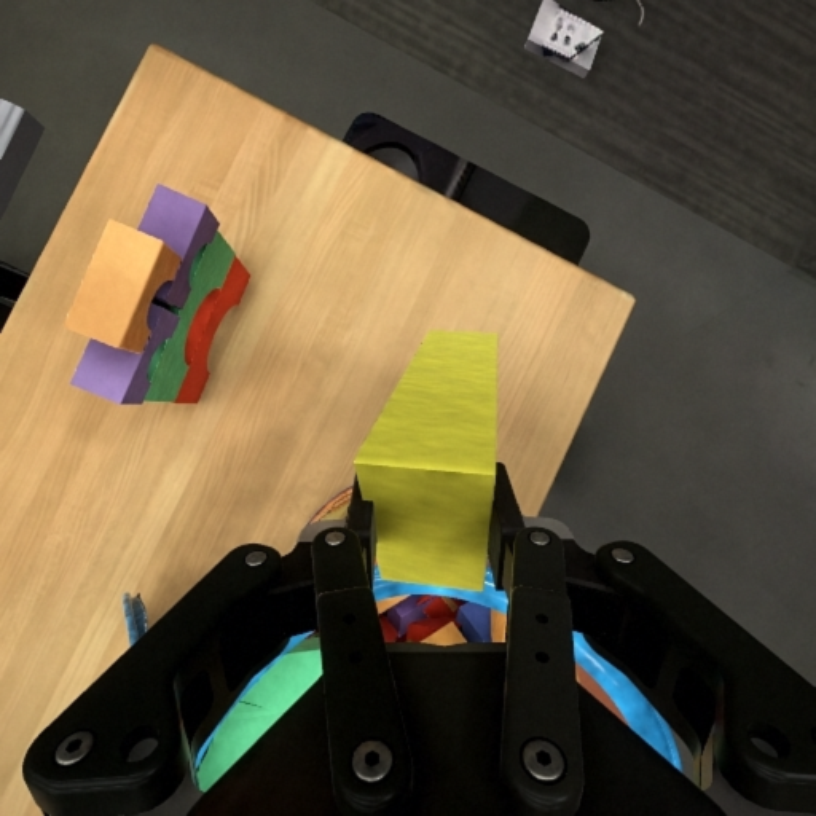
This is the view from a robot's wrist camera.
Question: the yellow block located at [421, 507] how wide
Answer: Approx. 3.7 centimeters

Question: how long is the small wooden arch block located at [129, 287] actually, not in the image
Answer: Approx. 7.5 centimeters

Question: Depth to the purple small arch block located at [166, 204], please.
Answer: Approx. 36.6 centimeters

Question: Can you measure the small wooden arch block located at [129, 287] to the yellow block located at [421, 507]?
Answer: Approx. 27.6 centimeters

